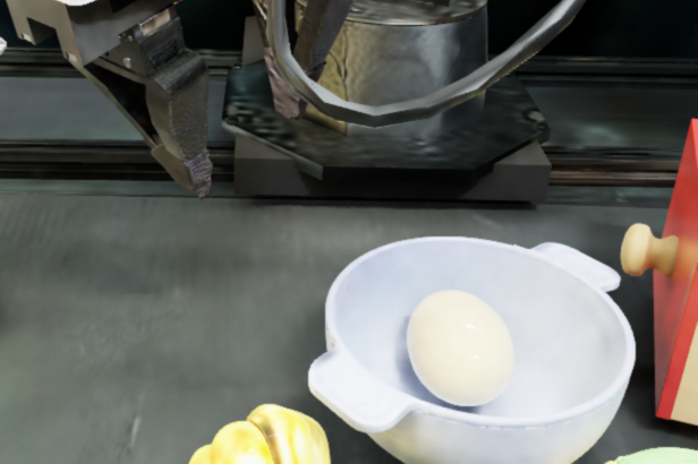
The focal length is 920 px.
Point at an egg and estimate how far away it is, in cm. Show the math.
Location: (479, 351)
Edges: (460, 291), (460, 406)
Size in the image = 406 − 291 = 115 px
Actual size ≈ 4.8 cm
Distance from the camera = focal length × actual size ÷ size in the image = 920 × 4.8 ÷ 115 = 38.4 cm
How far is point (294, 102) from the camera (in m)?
0.396
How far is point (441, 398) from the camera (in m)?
0.384
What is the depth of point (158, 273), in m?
0.487
